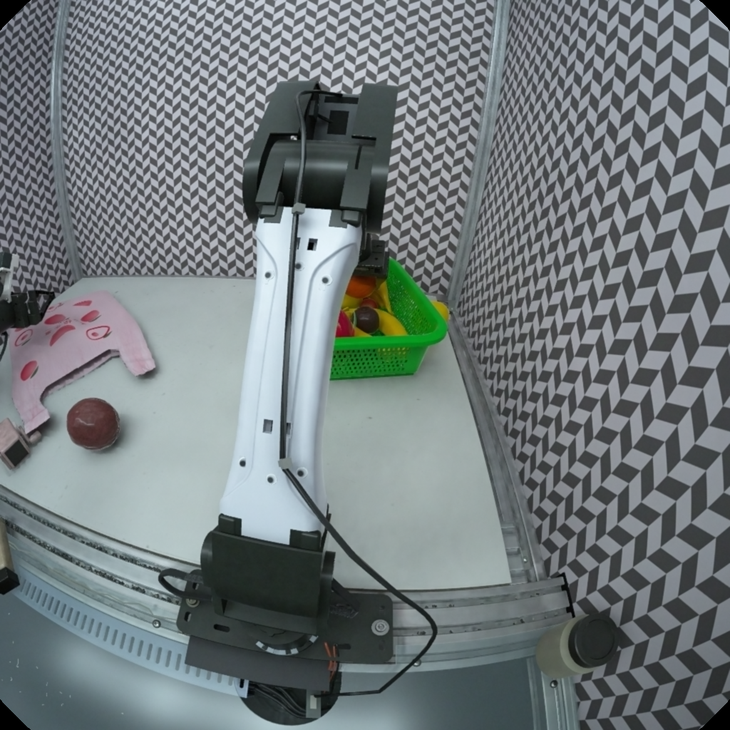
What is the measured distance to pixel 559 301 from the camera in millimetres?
413

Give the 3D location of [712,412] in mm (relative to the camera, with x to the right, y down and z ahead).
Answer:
(266, 36, 162)

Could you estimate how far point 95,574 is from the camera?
24.3 cm

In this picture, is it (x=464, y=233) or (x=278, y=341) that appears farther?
(x=464, y=233)

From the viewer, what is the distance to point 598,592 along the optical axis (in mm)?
241

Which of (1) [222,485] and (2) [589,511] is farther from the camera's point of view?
(1) [222,485]

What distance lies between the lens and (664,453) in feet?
0.685

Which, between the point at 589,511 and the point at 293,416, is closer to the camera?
the point at 293,416

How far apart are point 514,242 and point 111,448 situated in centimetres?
74.0

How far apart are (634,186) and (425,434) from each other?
0.419 metres

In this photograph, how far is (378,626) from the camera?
0.802ft

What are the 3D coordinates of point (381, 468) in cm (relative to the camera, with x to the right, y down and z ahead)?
(2.2, 13.3, 42.5)

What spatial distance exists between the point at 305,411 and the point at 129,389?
1.543ft

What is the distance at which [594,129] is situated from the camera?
0.285 meters

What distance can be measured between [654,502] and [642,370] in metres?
0.125

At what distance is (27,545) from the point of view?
232mm

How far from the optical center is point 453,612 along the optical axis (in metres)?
0.280
